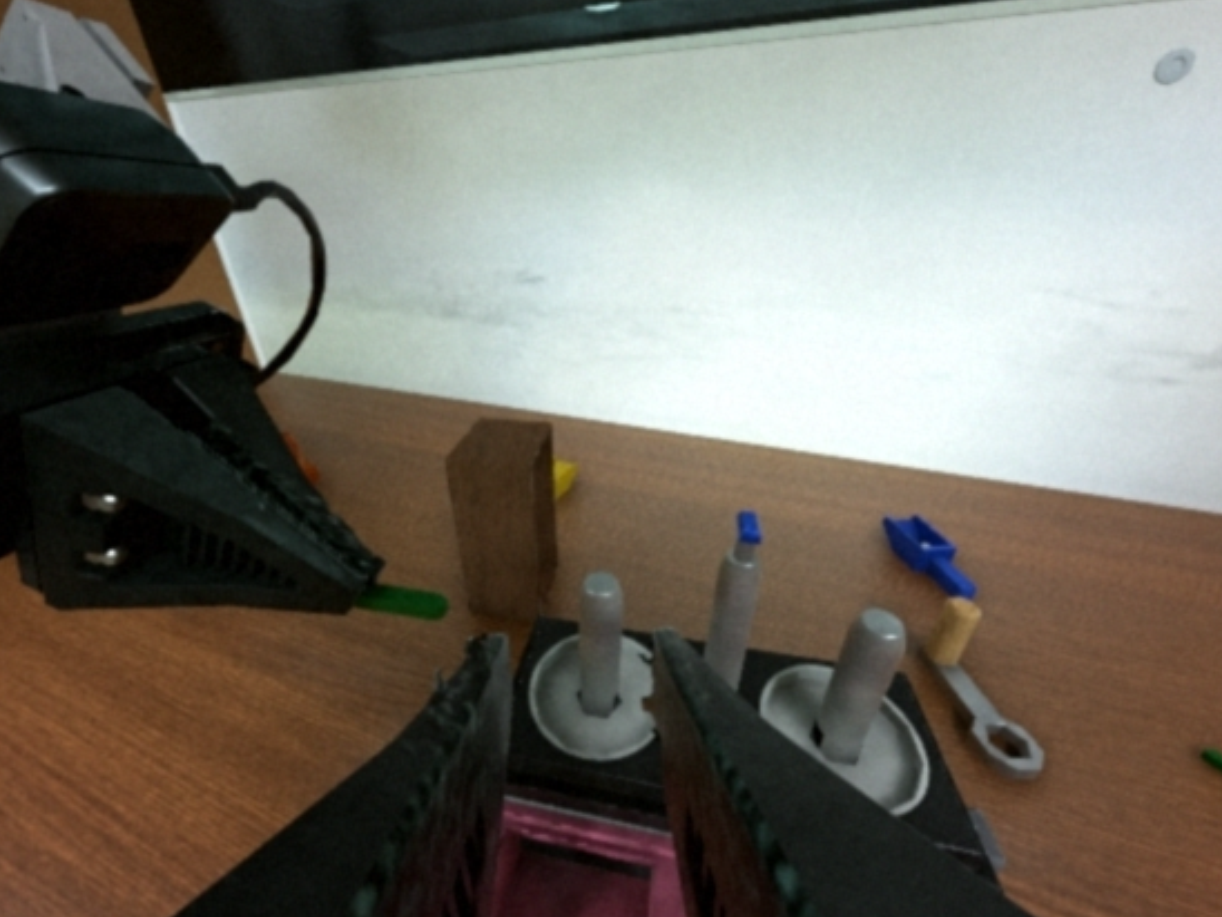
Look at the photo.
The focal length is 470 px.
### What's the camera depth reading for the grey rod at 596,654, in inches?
5.0 inches

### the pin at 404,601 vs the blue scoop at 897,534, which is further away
the blue scoop

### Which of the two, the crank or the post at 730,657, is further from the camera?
the crank

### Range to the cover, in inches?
12.1 inches

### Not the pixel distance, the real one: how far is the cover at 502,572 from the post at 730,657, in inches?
8.2 inches

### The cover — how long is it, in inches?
5.3 inches

